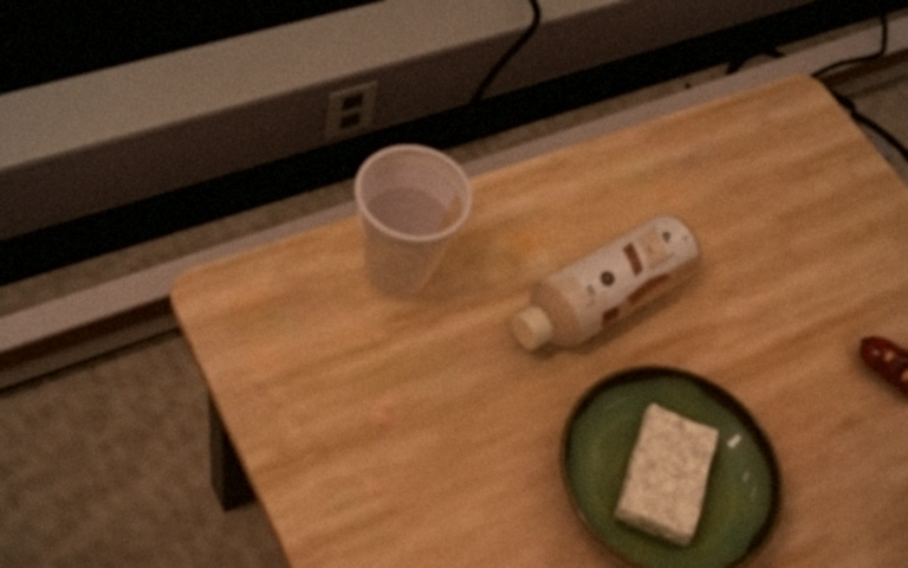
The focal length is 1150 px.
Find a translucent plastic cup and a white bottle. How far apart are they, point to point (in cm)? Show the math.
Translucent plastic cup: at (408, 182), depth ≈ 106.5 cm
White bottle: at (576, 291), depth ≈ 105.2 cm
Difference in the image plane ≈ 18.5 cm
Depth difference = 106.5 - 105.2 = 1.3 cm
Total distance = √(difference in the image plane² + depth difference²) = √(18.5² + 1.3²) = 18.5 cm
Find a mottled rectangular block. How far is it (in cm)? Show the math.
Position in the image: (660, 509)
Edge pixels: (650, 533), (685, 418)
Span in the image = √((685 - 650)² + (533 - 418)²) = 120 px
Physical span ≈ 11.0 cm
Depth = focal length · physical span / span in the image = 1150 · 11.0 / 120 = 105.4 cm
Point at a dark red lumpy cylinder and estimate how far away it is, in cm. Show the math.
Position in the image: (877, 348)
Edge pixels: (879, 376), (900, 345)
Span in the image = √((900 - 879)² + (376 - 345)²) = 37 px
Physical span ≈ 3.7 cm
Depth = focal length · physical span / span in the image = 1150 · 3.7 / 37 = 115.0 cm
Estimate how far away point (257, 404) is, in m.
1.014
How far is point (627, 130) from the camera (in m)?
1.260
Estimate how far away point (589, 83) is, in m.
1.827
